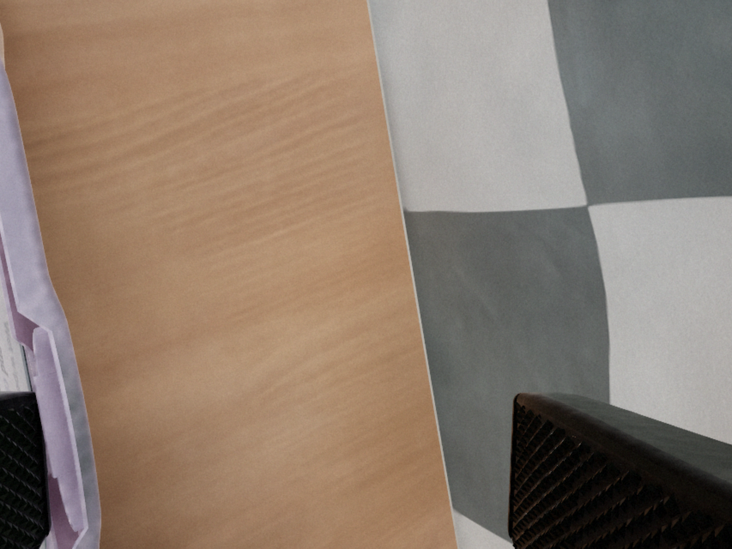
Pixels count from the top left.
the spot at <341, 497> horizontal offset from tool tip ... 7 mm to the right
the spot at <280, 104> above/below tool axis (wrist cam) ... 68 mm up
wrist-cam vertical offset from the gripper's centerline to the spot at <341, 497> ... 100 mm down
